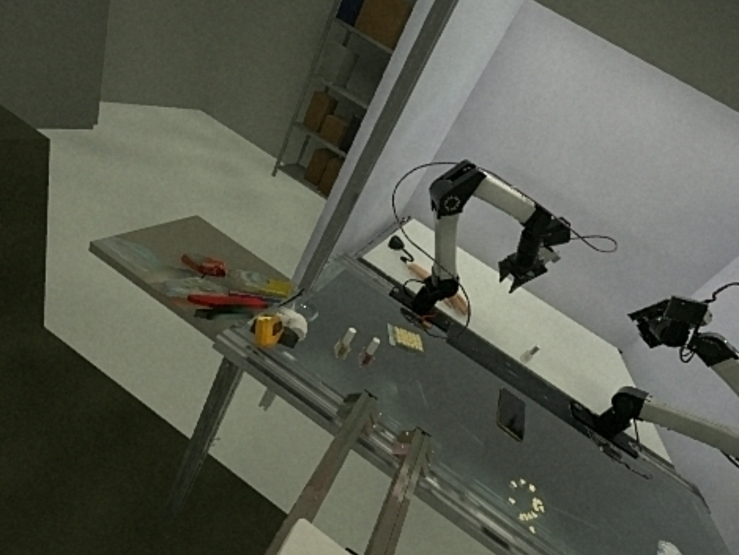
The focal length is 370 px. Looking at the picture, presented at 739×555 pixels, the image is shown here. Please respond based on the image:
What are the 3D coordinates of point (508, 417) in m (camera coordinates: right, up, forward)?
(0.326, -0.329, 0.873)

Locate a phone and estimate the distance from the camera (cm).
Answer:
[516,426], 85.8 cm

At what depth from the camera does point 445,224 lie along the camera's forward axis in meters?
0.938

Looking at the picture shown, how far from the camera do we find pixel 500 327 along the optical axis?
1300 mm

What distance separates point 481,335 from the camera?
3.878 feet

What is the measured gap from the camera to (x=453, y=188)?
867mm

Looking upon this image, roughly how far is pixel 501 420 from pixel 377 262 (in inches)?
24.14

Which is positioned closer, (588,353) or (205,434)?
(205,434)

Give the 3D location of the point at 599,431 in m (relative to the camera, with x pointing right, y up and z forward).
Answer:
(0.633, -0.424, 1.027)

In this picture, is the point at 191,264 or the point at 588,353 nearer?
the point at 191,264

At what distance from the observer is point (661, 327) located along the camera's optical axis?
3.117 feet

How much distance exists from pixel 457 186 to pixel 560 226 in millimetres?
334

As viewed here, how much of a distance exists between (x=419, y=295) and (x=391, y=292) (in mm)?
85

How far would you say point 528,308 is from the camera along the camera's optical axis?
62.82 inches

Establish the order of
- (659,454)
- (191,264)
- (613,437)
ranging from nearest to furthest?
(191,264)
(613,437)
(659,454)

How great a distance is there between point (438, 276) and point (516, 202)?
0.266 m

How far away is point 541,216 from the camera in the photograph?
94.7 centimetres

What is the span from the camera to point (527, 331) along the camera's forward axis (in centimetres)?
138.0

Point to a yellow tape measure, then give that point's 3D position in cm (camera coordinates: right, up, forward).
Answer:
(270, 325), at (-18.4, -8.9, 67.7)
